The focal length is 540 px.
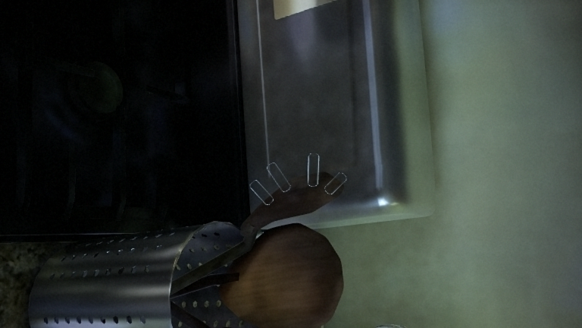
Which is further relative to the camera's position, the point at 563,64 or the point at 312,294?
the point at 563,64

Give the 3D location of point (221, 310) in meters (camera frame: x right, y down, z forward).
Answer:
(-0.064, 0.135, 0.500)

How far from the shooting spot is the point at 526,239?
56.7cm

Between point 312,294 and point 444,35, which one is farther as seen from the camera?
point 444,35

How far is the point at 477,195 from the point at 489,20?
0.653 ft

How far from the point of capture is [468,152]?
61.0 cm

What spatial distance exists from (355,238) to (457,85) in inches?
8.71

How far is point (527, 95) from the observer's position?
581mm

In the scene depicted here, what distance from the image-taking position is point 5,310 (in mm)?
460

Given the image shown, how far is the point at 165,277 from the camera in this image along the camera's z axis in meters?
0.388

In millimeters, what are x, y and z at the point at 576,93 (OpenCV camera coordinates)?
(294, -72, 555)

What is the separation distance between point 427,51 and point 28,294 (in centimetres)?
50.0

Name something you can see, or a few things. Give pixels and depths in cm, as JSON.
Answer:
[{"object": "brown slotted utensil", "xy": [305, 196], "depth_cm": 42.9}]

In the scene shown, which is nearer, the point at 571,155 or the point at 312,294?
the point at 312,294

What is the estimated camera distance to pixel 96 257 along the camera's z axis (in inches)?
17.73

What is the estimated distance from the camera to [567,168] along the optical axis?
1.812 ft

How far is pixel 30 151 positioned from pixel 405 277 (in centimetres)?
42.4

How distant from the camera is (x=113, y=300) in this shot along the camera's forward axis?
0.411m
